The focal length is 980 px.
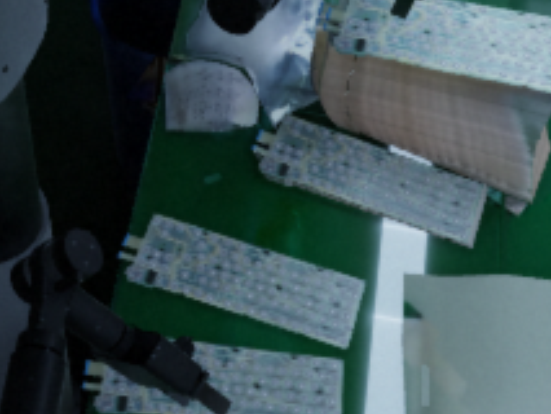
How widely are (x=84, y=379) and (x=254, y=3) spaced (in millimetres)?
1140

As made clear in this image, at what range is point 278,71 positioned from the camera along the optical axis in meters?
1.670

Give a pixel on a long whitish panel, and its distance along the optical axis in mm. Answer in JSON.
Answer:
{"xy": [549, 50], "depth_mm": 1481}

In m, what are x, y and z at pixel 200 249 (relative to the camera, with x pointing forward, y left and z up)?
(1.510, 0.117, -0.066)

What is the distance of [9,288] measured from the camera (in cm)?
144.2

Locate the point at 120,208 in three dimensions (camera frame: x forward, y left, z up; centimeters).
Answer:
(242.1, 38.8, -0.3)

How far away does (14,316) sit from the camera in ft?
4.998

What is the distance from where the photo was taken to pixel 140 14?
228.9 centimetres

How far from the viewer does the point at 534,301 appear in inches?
58.21

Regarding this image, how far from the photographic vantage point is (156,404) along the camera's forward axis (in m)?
1.365

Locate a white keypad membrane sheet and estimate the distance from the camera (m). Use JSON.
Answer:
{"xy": [190, 257], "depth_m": 1.499}

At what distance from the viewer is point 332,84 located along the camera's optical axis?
1.560 m

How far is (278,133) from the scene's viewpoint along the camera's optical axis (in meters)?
1.632
